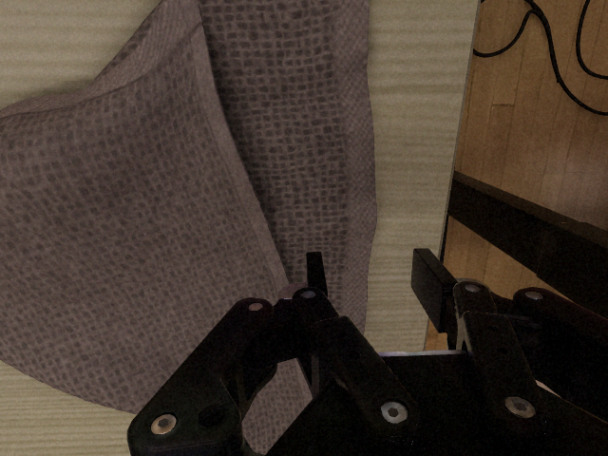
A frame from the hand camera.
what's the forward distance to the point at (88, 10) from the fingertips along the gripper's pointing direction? 2.1 cm
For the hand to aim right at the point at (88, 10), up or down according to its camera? Up
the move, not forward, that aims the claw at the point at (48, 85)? Left 14.5 cm, up 8.2 cm
